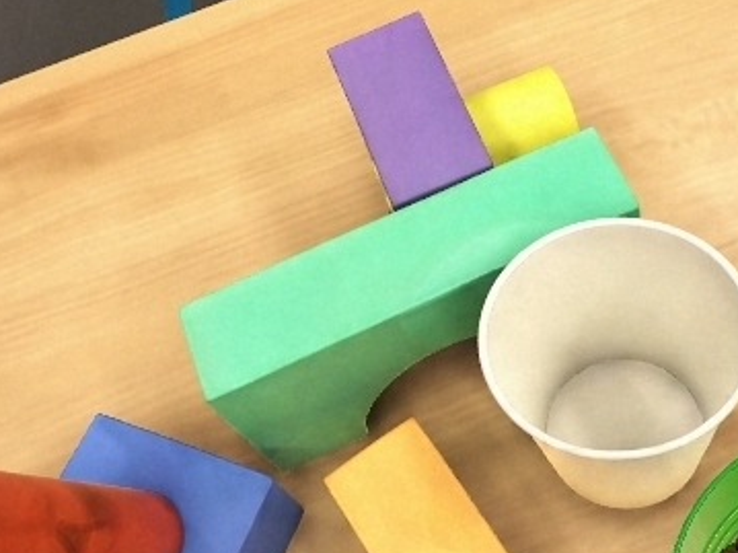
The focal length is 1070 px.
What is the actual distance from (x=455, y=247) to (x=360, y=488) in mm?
86

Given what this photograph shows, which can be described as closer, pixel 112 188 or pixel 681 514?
pixel 681 514

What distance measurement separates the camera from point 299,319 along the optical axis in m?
0.346

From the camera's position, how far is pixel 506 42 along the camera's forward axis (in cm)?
47.6

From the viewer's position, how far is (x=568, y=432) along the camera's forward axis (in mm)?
376

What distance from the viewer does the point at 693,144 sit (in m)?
0.429

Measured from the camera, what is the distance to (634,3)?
470 millimetres

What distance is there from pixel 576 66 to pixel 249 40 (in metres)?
0.154

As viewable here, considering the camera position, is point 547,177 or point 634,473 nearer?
point 634,473

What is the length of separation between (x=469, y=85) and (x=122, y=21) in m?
1.613

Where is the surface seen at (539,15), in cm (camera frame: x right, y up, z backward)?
(7.6, 11.6, -47.9)

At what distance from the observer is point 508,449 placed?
38.7 centimetres

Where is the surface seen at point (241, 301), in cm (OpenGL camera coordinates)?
(-4.1, -0.8, -35.5)

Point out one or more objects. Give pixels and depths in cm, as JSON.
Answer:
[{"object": "purple block", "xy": [416, 97], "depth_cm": 37.6}, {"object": "white cup", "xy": [605, 379], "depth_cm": 38.2}, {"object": "long green block", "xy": [292, 397], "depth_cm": 35.8}]

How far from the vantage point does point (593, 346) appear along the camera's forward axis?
0.377 m

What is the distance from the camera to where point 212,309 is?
35.6 centimetres

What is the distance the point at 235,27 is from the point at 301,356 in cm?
23.1

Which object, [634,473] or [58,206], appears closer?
[634,473]
